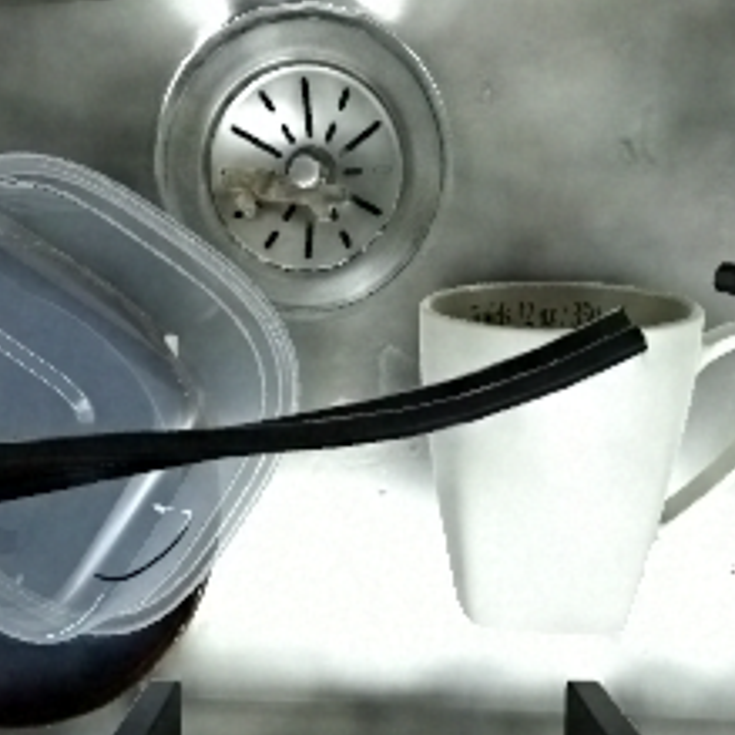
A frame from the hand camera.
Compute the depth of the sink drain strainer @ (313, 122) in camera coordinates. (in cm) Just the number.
33.6
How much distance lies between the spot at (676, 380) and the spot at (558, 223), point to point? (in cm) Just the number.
10.0
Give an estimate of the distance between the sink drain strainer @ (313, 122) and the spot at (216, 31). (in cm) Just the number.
5.2
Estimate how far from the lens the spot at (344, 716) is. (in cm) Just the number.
34.3
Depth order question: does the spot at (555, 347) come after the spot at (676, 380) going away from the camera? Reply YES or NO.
NO
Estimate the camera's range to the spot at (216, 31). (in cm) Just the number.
31.6
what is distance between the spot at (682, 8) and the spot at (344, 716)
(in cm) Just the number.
32.1
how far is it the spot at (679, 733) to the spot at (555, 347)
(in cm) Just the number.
28.8
